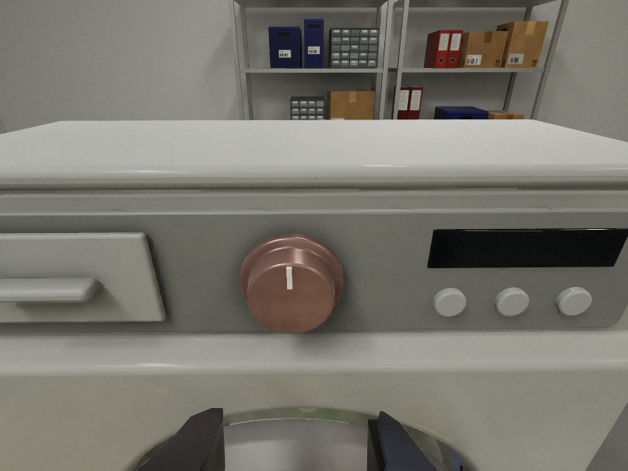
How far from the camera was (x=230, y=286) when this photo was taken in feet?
0.549

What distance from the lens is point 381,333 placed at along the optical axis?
18.6 cm

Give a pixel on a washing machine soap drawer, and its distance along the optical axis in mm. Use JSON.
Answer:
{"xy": [61, 260], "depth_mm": 154}

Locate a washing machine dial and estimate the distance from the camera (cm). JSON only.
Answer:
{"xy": [284, 265], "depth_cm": 14.0}

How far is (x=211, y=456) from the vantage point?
10.5 centimetres

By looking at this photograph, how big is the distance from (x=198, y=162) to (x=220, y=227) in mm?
30

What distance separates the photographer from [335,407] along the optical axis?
18.6 centimetres

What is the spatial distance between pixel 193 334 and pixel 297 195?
9.9 cm

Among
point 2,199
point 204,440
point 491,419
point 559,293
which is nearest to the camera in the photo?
point 204,440

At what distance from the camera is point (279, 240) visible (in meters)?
0.149

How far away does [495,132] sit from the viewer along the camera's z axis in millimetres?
217

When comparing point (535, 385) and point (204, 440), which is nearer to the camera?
point (204, 440)

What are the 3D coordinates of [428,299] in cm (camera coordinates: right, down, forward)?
(5.8, 3.3, 17.2)

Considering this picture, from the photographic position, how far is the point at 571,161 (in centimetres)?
15.0

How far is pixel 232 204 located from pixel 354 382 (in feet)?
0.362

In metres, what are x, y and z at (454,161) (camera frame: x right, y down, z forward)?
(0.062, -0.033, 0.151)

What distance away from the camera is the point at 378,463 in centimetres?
10.1

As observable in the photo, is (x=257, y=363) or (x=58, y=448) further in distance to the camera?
(x=58, y=448)

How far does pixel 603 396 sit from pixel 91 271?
271mm
